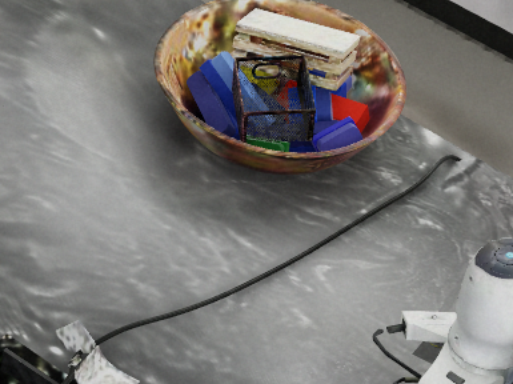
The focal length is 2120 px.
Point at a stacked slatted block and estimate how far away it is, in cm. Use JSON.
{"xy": [337, 51], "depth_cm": 295.3}
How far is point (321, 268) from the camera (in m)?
2.789
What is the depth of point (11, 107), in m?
2.944
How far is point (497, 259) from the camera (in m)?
2.277
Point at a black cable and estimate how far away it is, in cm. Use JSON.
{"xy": [103, 375], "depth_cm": 256.8}
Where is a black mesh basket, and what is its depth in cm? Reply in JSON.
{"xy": [309, 112], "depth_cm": 285.6}
